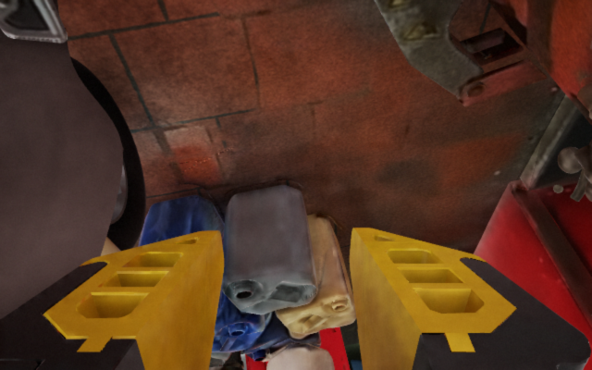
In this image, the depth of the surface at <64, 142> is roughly 20.5 inches.
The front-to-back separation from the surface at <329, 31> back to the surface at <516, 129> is 17.5 inches.
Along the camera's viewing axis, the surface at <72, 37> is 37.1 inches out.
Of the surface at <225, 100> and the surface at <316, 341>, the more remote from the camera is the surface at <316, 341>.
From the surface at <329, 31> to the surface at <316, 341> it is 47.3 inches.
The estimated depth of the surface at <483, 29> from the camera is 44.3 inches.
